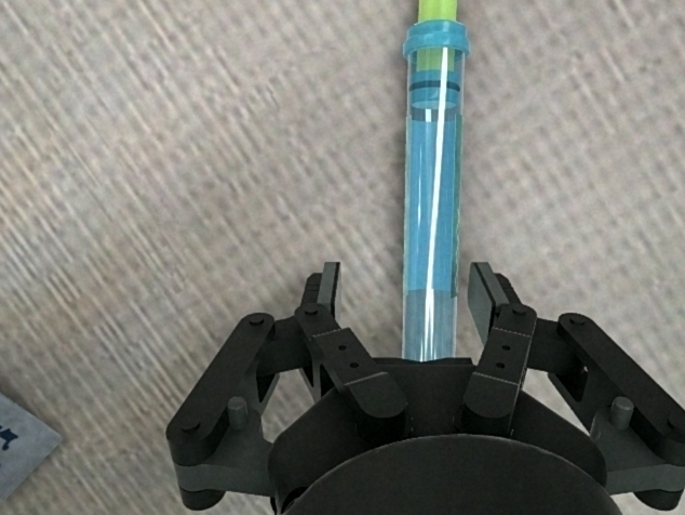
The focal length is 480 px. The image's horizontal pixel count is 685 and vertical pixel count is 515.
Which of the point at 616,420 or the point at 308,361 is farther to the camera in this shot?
the point at 308,361

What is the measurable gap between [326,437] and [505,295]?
93 mm

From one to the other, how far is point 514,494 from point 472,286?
13.6 centimetres

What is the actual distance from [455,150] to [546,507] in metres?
0.17

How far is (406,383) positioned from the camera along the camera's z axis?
0.14 meters

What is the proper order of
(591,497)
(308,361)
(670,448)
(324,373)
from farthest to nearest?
(308,361) → (324,373) → (670,448) → (591,497)

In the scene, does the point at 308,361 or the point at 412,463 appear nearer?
the point at 412,463

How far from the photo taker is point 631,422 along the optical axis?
128 mm

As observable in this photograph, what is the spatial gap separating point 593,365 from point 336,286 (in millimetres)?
94

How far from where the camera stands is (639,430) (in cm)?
12.5

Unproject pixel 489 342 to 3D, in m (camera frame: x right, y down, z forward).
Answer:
(0.045, 0.026, 0.145)

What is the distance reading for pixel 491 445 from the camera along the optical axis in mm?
85

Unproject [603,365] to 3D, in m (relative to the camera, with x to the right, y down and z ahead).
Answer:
(0.078, 0.032, 0.141)

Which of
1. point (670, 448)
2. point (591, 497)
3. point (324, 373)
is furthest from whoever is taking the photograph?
point (324, 373)

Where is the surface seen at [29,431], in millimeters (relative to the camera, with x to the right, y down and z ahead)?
(-170, 94, 272)

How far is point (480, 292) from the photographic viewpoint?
19.3cm

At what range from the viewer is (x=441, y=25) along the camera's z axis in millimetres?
207

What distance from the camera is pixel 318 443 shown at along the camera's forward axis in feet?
0.40

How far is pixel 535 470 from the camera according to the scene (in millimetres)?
82

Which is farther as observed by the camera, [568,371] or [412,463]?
[568,371]

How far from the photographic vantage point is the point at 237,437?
131 millimetres

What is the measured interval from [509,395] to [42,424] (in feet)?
0.86

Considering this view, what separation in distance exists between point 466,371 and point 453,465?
0.209 feet
